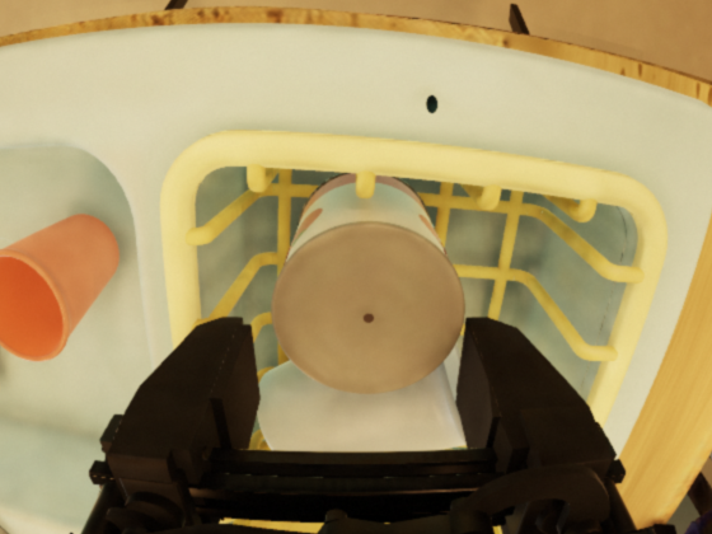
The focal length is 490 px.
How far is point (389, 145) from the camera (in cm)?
10.5
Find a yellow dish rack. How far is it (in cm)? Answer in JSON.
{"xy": [309, 151], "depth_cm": 10.4}
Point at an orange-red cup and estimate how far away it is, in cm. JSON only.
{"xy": [59, 266], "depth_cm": 13.7}
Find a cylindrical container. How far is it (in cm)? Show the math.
Location: (371, 298)
Opposite edges: (287, 255), (463, 318)
Apparent size = sqrt((463 - 287)^2 + (318 - 255)^2) = 187 px
Physical size ≈ 4.4 cm
Depth = focal length * physical size / apparent size = 490 * 4.4 / 187 = 11.5 cm
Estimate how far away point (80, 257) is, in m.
0.15
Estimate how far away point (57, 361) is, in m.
0.21
